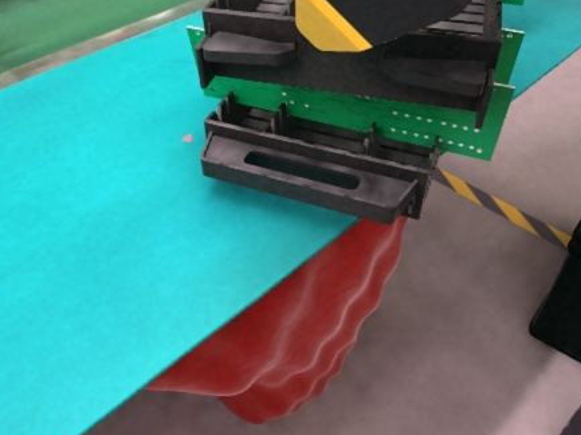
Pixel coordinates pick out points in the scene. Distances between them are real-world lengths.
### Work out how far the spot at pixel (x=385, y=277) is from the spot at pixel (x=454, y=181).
My estimate is 81.5 cm.

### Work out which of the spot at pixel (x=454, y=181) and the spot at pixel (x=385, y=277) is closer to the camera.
That would be the spot at pixel (x=385, y=277).

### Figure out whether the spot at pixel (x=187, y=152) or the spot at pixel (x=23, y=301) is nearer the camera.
The spot at pixel (x=23, y=301) is closer to the camera.

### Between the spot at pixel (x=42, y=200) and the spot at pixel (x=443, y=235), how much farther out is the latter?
Around 92.9 cm deeper.

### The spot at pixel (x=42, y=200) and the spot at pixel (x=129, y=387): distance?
About 15.0 cm, straight-line.

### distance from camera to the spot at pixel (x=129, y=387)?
Maybe 24.6 cm.

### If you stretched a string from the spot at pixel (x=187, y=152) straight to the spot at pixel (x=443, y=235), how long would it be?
Estimated: 99.5 cm.

